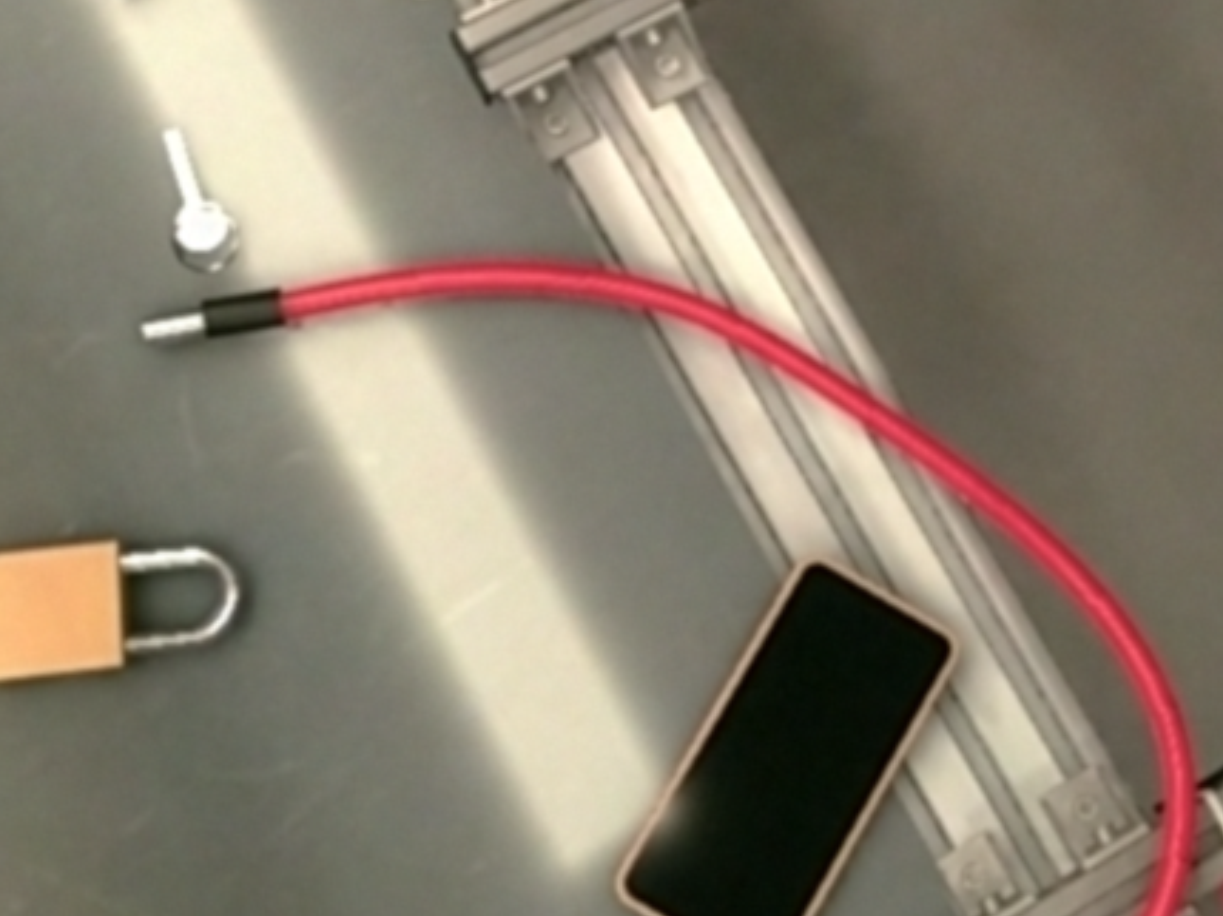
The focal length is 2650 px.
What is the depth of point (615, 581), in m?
1.023
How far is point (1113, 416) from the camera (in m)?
1.831
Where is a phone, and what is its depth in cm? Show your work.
Pixel: (829, 735)
Edge pixels: (707, 719), (870, 814)
Span in the image = √((870 - 707)² + (814 - 719)²) = 189 px
True span ≈ 7.2 cm
Depth = focal length × true span / span in the image = 2650 × 7.2 / 189 = 101.0 cm
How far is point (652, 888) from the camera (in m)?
0.990
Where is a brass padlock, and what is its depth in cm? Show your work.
Pixel: (41, 604)
Edge pixels: (100, 543), (113, 668)
Span in the image = √((113 - 100)² + (668 - 543)²) = 126 px
True span ≈ 4.6 cm
Depth = focal length × true span / span in the image = 2650 × 4.6 / 126 = 96.7 cm
